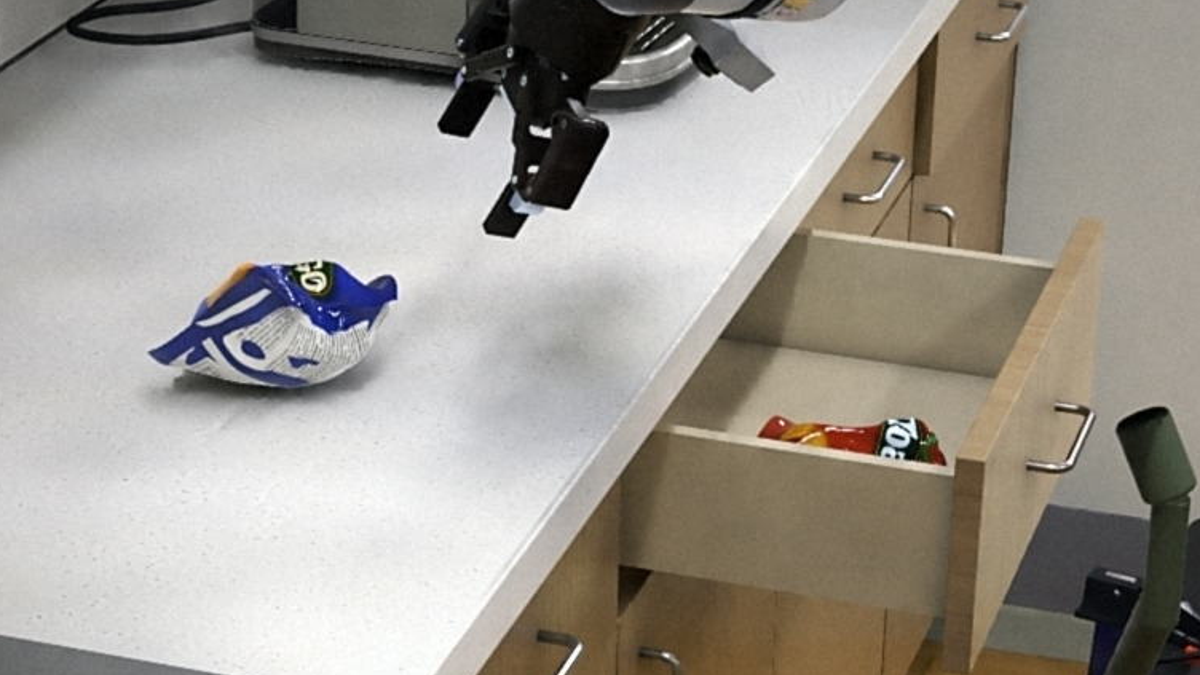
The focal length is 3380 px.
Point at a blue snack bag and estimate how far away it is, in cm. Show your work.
Location: (257, 305)
Edges: (266, 384), (278, 265)
Size in the image = sqrt((278 - 266)^2 + (384 - 265)^2) = 120 px
Real size ≈ 7.3 cm
Distance = focal length * real size / size in the image = 3380 * 7.3 / 120 = 205.6 cm
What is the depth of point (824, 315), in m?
2.525
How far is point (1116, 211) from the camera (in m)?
3.435
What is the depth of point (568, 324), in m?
2.167
